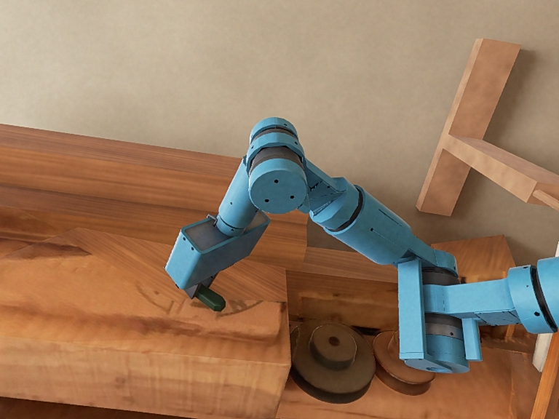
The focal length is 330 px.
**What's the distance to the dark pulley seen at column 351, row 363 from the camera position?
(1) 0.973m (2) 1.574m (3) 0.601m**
3

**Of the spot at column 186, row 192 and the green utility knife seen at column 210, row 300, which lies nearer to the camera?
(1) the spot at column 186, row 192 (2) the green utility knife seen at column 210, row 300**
2

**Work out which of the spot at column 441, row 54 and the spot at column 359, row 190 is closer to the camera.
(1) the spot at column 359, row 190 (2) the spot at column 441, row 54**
1

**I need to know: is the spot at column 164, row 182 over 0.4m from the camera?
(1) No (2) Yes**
2

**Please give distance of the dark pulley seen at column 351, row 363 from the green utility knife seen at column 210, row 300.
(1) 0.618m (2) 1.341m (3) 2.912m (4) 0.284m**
4

